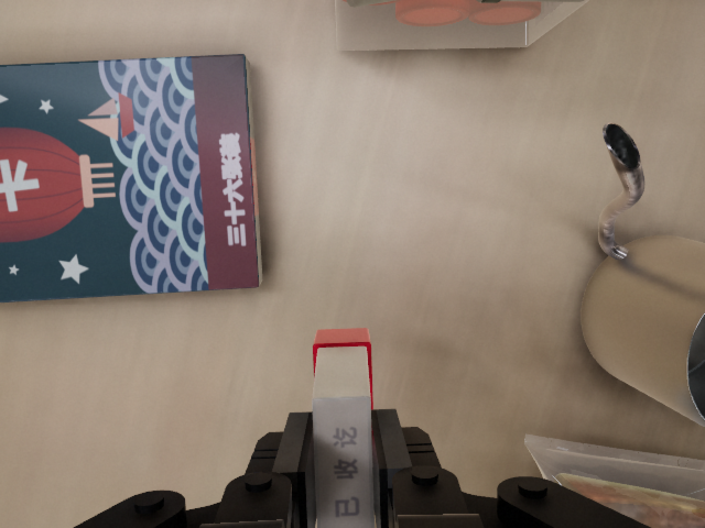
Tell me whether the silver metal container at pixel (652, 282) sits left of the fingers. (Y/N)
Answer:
N.
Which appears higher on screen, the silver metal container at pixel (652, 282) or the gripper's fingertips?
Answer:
The silver metal container at pixel (652, 282).
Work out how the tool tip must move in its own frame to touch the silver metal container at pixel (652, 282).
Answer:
11.8 centimeters right, then 3.2 centimeters up, then 8.4 centimeters forward.
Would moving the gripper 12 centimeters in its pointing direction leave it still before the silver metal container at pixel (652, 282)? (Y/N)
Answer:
N.
